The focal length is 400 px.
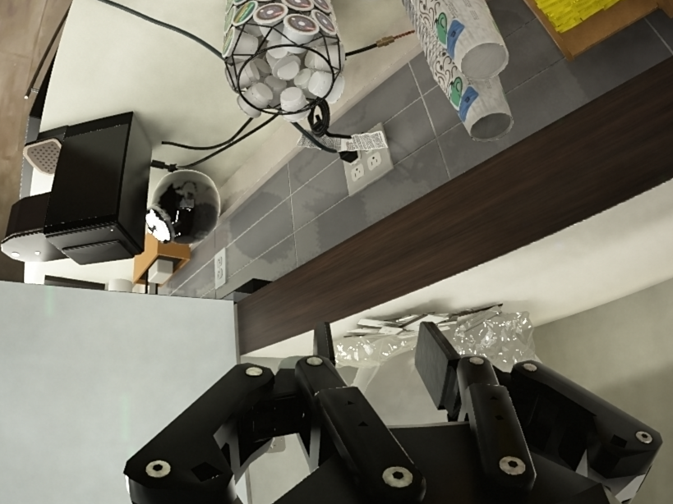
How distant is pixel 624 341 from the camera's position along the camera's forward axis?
0.38m

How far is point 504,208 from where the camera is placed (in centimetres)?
21.0

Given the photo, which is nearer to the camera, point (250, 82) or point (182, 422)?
point (182, 422)

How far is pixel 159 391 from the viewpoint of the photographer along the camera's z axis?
31.8cm

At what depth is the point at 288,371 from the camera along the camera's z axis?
0.415 ft

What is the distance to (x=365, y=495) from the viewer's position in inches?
2.67

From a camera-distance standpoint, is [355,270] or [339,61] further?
[339,61]

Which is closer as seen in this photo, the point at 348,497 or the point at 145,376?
the point at 348,497

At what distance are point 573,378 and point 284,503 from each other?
0.47 meters

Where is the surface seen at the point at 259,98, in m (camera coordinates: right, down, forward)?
(-0.117, -0.240, 0.593)

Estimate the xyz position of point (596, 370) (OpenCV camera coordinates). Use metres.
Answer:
(0.314, 0.136, 0.400)

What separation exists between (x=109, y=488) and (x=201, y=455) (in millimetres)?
286

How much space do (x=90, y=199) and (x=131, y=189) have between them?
10.5 centimetres

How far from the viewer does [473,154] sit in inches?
23.62

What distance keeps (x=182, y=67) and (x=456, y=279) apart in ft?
2.64

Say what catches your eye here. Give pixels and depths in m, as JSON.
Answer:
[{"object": "black coffee machine", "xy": [85, 224], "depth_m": 0.730}, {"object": "power cable", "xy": [182, 31], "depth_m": 0.614}, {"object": "coffee pod carousel", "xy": [263, 23], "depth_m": 0.491}]

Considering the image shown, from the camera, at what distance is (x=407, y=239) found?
258mm

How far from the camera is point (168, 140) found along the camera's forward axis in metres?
1.00
